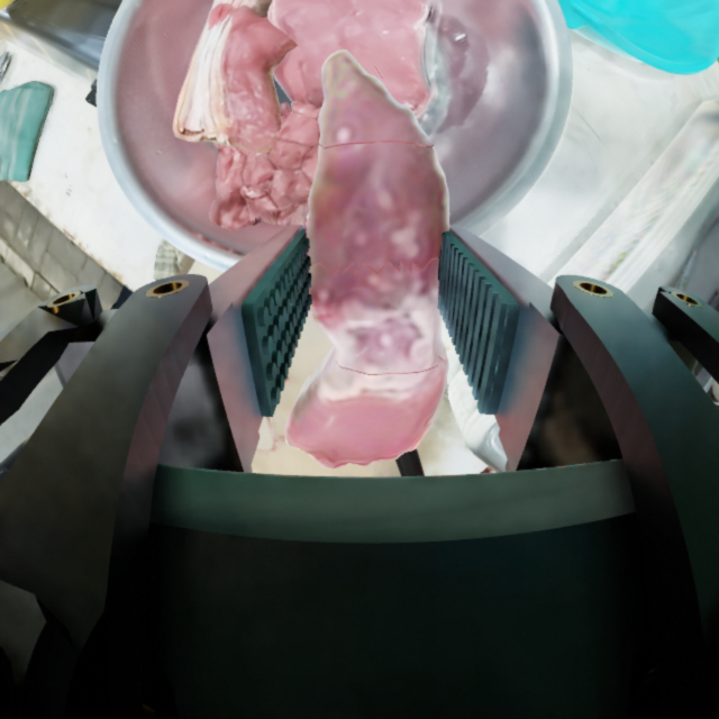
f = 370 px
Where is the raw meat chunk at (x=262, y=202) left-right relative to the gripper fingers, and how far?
Left by 7.5cm.
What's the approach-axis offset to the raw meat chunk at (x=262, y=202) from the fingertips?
14.8cm.
